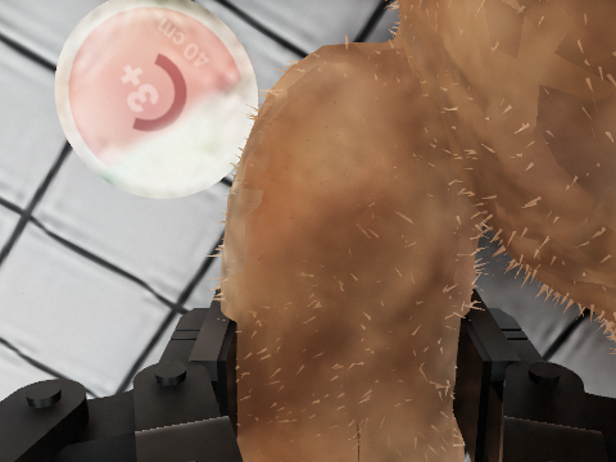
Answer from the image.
(1) Camera distance of pixel (419,291)?
Solution: 118 mm
(2) I want to know how far pixel (326,398) is from pixel (530,8).
Solution: 76 mm
(3) distance from camera to pixel (167,48)?
Solution: 158 mm
